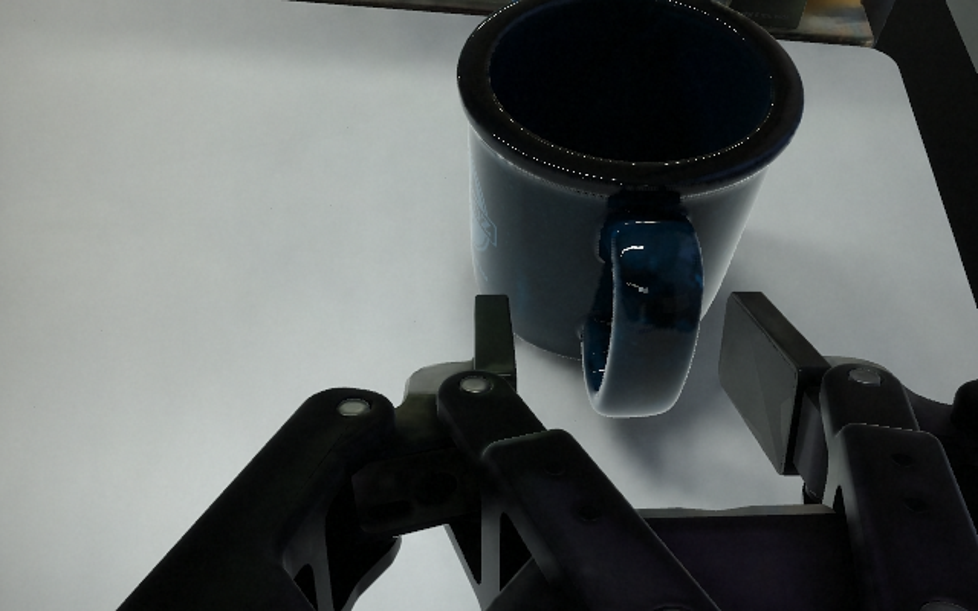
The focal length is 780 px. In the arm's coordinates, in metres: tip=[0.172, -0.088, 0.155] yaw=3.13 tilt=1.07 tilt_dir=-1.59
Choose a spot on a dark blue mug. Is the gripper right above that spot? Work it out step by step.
Dark blue mug: pixel (602, 115)
Going straight down, the gripper lands at: (570, 513)
Offset right in the picture: about 0.022 m
Offset up in the picture: about 0.144 m
Picture right, in the arm's axes = (cos(yaw), sin(yaw)) = (cos(3.13), sin(3.13)) = (-1.000, 0.012)
Picture up, in the arm's axes = (-sin(yaw), cos(yaw)) = (-0.012, -1.000)
Move = offset right * picture right + offset up * picture up = 0.022 * (-1.000, 0.012) + 0.144 * (-0.012, -1.000) = (-0.024, -0.144) m
Target = tip + move = (0.172, -0.088) + (-0.024, -0.144) = (0.148, -0.232) m
Distance to move = sqrt((-0.024)^2 + (-0.144)^2) = 0.146 m
Lined up (within 0.02 m)? 0.146 >= 0.02, so no
